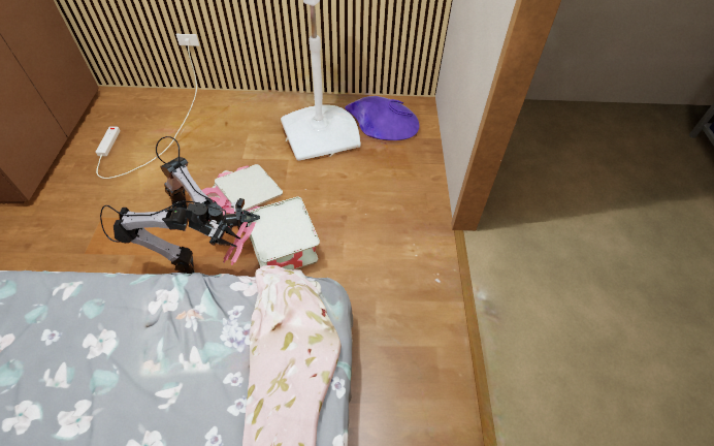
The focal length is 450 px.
[request] Depth check: which is nearer the camera, the point at <645, 380> or the point at <248, 98>?
[reply] the point at <645, 380>
[request] What's the z-distance of the pink floral blanket near <290, 424> from the camera?
[reply] about 1.42 metres
[request] At what distance from the camera does the loose white panel near <248, 179> appear?
[reply] about 2.44 metres
[request] i need the depth for the point at <213, 279>
[reply] about 1.81 metres
[request] Depth to the point at <444, 437>, please.
[reply] about 1.69 metres
[request] Between the pink floral blanket near <290, 424> and the loose white panel near <248, 179>, how far is it?
[reply] about 1.40 metres
[request] In this picture, how far from the camera is the point at <223, 145>?
[reply] about 2.65 metres
